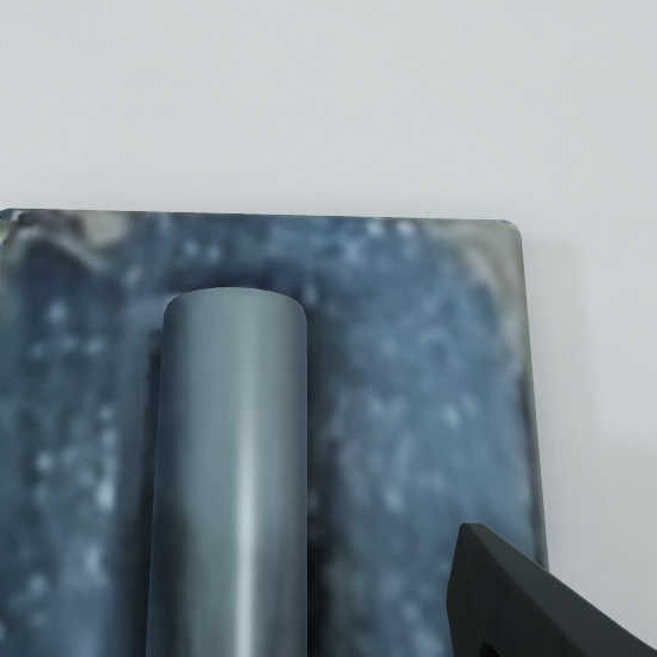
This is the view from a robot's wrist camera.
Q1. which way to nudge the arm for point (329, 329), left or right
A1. Right

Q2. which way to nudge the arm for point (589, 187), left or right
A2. Right

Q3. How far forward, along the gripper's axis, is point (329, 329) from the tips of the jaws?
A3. 0.048 meters

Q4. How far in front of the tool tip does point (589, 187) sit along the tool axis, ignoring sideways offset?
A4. 0.115 meters

